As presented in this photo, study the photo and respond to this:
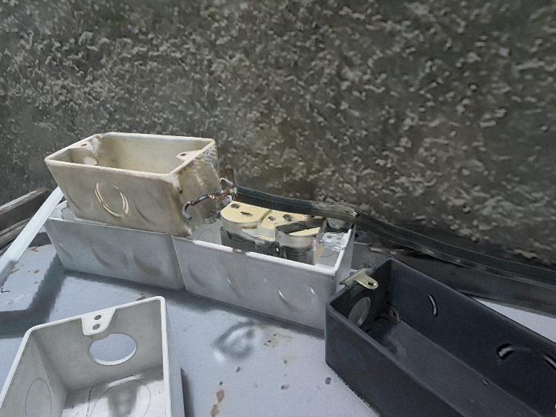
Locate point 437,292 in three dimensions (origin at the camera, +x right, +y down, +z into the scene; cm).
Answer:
(8.2, 4.3, 17.1)

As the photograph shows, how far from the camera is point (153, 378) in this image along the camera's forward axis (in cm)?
17.3

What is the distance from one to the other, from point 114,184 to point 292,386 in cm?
15.5

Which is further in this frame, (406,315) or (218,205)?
(218,205)

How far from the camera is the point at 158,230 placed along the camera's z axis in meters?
0.210

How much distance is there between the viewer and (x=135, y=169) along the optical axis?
265mm

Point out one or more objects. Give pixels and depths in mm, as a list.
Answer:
- black cord (483, 266): 202 mm
- white cover plate (9, 255): 189 mm

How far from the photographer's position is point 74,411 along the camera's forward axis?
0.159m

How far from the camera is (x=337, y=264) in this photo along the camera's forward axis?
0.579 ft

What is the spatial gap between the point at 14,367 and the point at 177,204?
0.102m

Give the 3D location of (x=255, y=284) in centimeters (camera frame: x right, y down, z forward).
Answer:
(-1.4, 4.5, 19.9)

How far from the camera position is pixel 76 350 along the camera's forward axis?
159 millimetres

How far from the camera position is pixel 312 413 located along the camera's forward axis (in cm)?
15.9

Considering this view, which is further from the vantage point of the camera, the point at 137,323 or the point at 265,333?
the point at 265,333

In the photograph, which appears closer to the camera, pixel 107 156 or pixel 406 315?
pixel 406 315

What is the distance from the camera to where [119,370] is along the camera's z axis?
0.173 meters

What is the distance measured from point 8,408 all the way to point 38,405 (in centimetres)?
2.2

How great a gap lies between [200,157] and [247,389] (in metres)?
0.134
